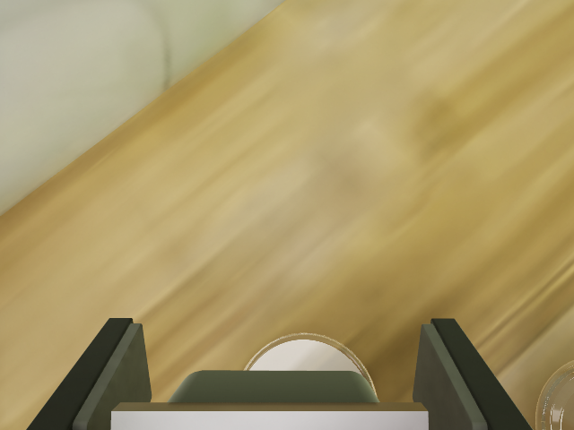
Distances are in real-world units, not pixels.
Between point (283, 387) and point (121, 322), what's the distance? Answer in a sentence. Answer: The actual distance between point (283, 387) and point (121, 322) is close to 86 mm.
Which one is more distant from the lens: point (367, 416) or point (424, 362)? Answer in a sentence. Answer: For point (367, 416) versus point (424, 362), the deeper object is point (424, 362).
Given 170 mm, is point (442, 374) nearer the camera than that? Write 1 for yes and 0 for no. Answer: 1
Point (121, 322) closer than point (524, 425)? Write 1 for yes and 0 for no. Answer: 0
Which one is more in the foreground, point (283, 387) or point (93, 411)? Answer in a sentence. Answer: From the camera's viewpoint, the closer of point (283, 387) and point (93, 411) is point (283, 387).
